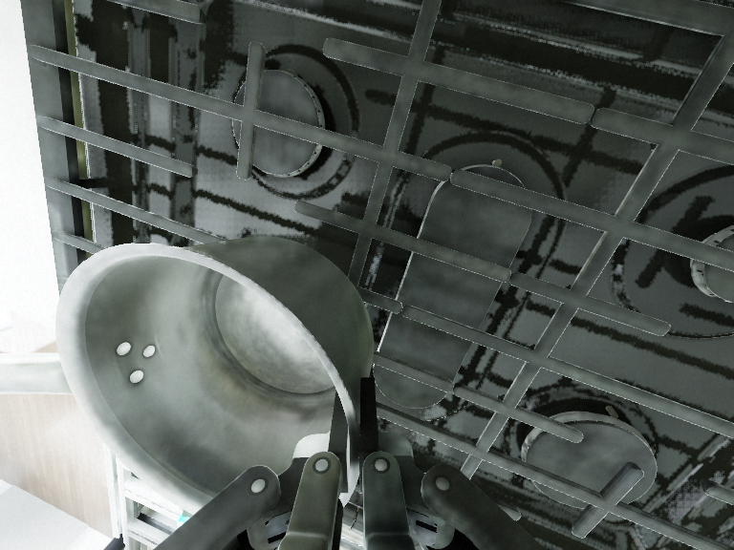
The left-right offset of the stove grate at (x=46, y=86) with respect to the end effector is 25.6 centimetres to the left.
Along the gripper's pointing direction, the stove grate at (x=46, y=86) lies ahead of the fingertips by 16.4 centimetres.
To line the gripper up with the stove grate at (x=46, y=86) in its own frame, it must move 16.5 centimetres up.
